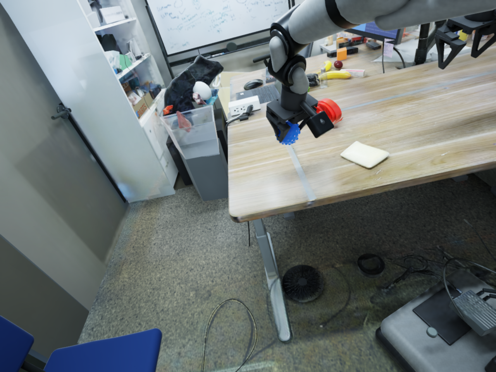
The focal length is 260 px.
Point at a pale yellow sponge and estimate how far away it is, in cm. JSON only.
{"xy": [365, 159], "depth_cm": 72.8}
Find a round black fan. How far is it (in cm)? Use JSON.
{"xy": [295, 282], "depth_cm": 143.3}
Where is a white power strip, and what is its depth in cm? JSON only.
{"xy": [235, 111], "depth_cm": 119.9}
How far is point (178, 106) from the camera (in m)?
1.989
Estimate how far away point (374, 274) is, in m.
1.350
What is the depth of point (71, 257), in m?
1.561
